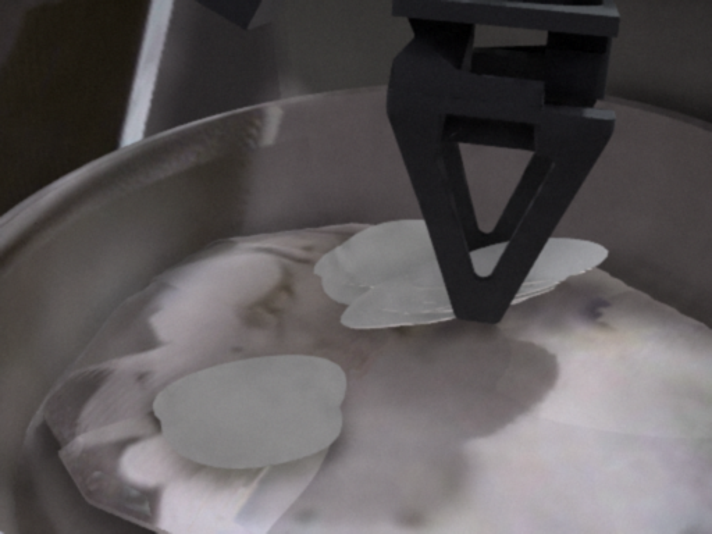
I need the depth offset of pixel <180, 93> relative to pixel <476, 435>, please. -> 24.6 cm
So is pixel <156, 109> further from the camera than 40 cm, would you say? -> yes
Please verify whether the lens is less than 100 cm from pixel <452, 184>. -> yes
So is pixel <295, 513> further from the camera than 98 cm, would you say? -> no
